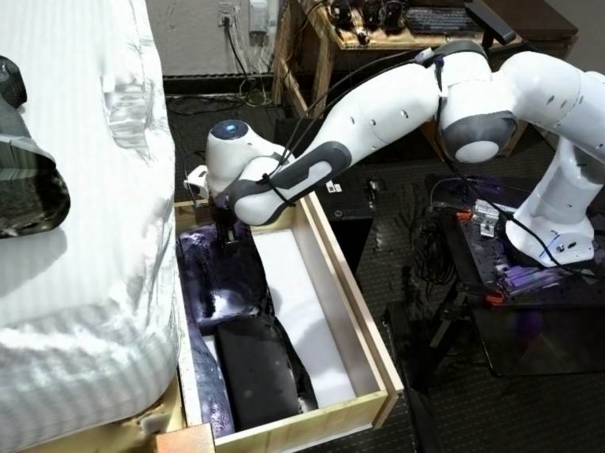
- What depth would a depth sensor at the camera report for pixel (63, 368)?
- About 53.2 cm
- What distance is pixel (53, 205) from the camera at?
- About 50.2 cm
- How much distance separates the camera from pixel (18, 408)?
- About 52.9 cm
